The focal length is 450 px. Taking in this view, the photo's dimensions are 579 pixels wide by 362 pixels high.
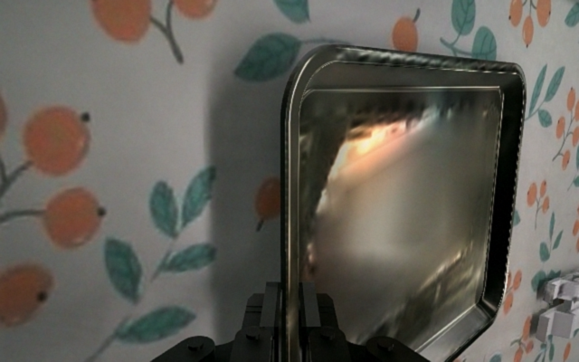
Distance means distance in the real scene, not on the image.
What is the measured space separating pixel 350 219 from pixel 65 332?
13.4 cm

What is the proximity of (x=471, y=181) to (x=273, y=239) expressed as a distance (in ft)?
0.583

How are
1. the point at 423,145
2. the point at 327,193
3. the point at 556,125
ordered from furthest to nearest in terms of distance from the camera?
the point at 556,125
the point at 423,145
the point at 327,193

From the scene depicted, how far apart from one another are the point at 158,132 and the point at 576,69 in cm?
43.6

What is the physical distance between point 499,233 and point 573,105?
7.24 inches

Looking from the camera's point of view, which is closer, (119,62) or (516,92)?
(119,62)

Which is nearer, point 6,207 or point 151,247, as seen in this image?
point 6,207

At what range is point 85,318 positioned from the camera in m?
0.168

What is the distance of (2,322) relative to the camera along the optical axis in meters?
0.150

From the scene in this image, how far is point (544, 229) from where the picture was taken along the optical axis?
0.452m

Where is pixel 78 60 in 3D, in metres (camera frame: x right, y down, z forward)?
(-0.072, -0.041, 0.152)

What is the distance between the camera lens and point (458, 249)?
327 mm

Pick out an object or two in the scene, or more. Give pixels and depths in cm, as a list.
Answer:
- white slotted holder (564,326): 47.9 cm

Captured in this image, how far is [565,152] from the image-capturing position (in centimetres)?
45.7

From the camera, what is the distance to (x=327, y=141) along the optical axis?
0.204m

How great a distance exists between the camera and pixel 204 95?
0.185 metres

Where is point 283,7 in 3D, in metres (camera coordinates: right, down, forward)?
(-0.003, -0.079, 0.203)

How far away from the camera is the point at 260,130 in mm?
206
